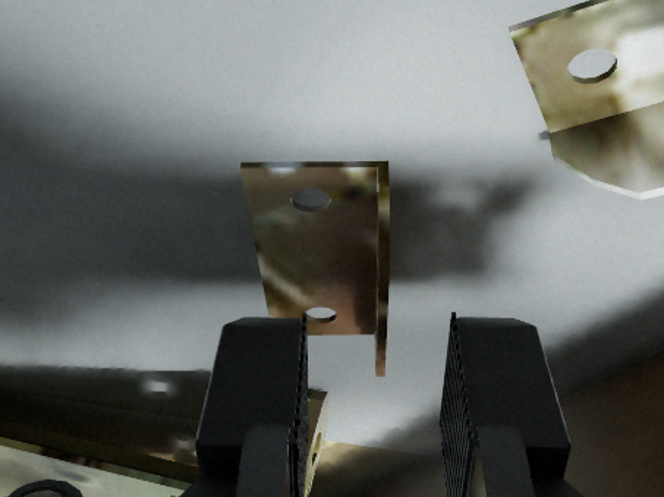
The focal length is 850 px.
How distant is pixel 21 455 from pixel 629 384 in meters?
0.09

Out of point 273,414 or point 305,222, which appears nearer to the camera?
point 273,414

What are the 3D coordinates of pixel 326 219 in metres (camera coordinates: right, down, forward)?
(-0.001, -0.004, 0.103)

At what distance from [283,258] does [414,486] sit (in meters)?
0.08

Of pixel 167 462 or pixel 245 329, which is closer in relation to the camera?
pixel 245 329

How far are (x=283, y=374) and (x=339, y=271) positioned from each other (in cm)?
3.3

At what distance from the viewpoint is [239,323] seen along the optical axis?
88 millimetres

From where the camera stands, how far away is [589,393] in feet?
0.46

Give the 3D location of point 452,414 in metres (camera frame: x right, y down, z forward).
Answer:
(0.012, 0.017, 0.086)

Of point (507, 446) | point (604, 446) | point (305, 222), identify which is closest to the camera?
point (507, 446)

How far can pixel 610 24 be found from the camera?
77 mm

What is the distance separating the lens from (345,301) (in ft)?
0.39

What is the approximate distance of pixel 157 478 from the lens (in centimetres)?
12.4

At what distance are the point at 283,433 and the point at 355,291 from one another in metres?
0.04

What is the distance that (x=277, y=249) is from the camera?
0.356ft

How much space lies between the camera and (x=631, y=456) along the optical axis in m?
0.13

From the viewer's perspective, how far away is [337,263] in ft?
0.36

